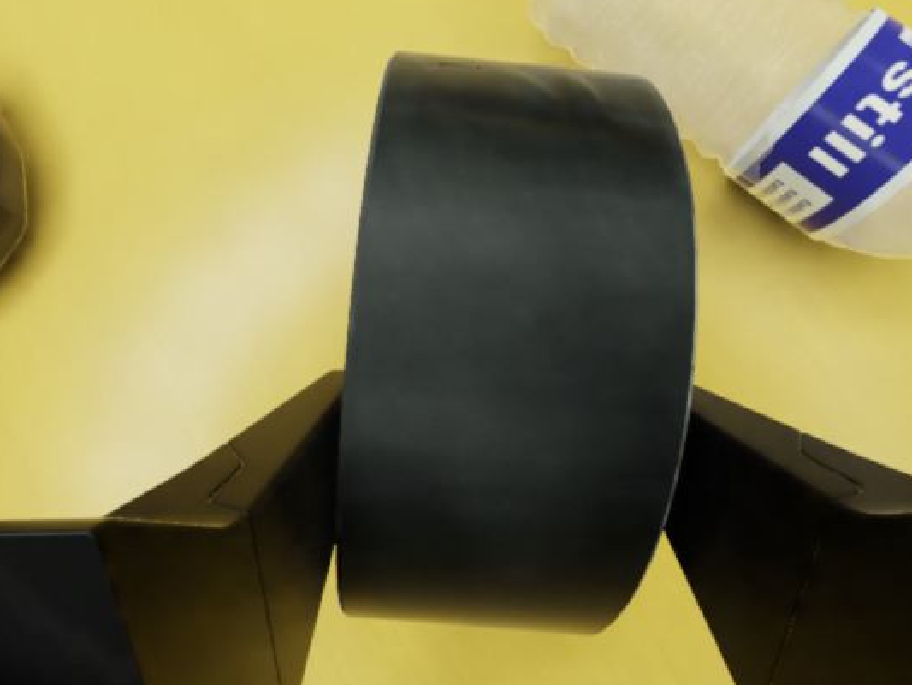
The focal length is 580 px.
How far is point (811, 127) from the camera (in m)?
0.175
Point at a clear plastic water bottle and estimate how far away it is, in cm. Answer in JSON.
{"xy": [909, 136], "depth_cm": 16.6}
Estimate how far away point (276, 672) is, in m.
0.071
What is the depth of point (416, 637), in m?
0.201
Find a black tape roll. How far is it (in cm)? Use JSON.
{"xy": [577, 375], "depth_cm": 8.1}
